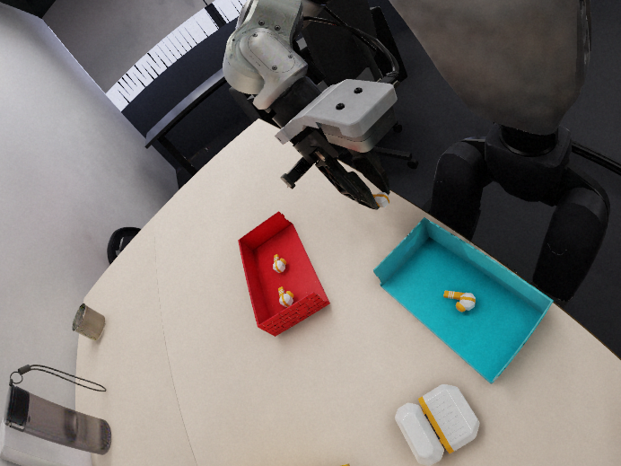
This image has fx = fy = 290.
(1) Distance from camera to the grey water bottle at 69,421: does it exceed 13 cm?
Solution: Yes
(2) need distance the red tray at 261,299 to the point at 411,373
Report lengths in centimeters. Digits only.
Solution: 19.2
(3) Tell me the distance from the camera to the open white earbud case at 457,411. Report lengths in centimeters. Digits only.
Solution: 16.2
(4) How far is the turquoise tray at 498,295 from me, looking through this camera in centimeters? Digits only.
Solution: 21.2
